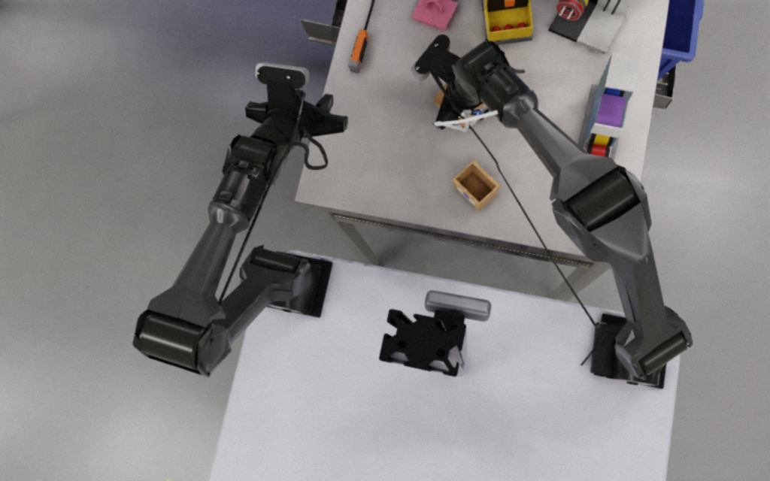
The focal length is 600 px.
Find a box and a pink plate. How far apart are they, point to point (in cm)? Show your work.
Box: at (474, 176), depth ≈ 108.0 cm
Pink plate: at (428, 8), depth ≈ 115.8 cm
Gap across the image ≈ 33.9 cm
Depth gap = 115.8 − 108.0 = 7.8 cm
Total distance = √(gap across the image² + depth gap²) = √(33.9² + 7.8²) = 34.8 cm
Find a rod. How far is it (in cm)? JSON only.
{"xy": [362, 38], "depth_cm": 114.5}
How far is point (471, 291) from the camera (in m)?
1.086
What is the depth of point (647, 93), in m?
1.074
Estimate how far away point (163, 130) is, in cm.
209.9
